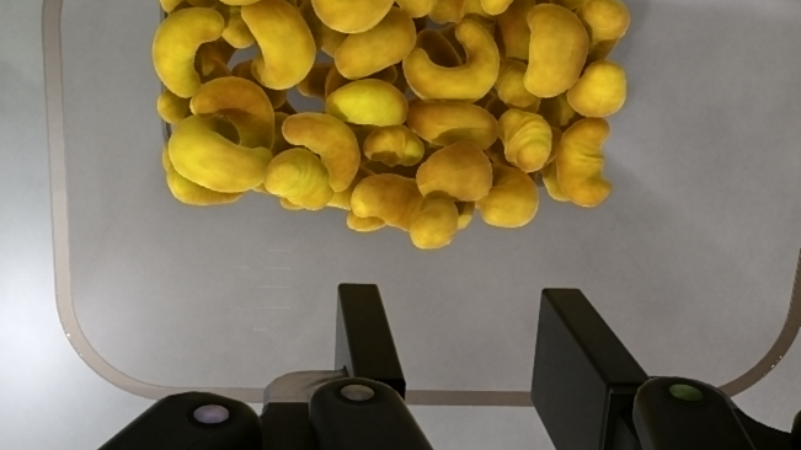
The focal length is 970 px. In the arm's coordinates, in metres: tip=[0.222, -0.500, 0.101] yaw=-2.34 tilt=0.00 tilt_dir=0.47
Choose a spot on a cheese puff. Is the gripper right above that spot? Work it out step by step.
Cheese puff: at (459, 169)
Spot straight below the gripper: (385, 148)
Error right in the picture ≈ 0.020 m
Error up in the picture ≈ -0.001 m
Picture right, in the arm's axes = (cos(yaw), sin(yaw)) = (cos(-2.34), sin(-2.34)) = (-0.696, -0.718)
Picture up, in the arm's axes = (-sin(yaw), cos(yaw)) = (0.718, -0.696)
Move = error right × picture right + error up × picture up = 0.020 × (-0.696, -0.718) + (-0.001) × (0.718, -0.696) = (-0.015, -0.014) m
Goal = tip + move = (0.222, -0.500) + (-0.015, -0.014) = (0.207, -0.514) m
Length of the move = √((-0.015)² + (-0.014)²) = 0.021 m
Lined up (within 0.02 m)? 0.021 ≥ 0.02, so no
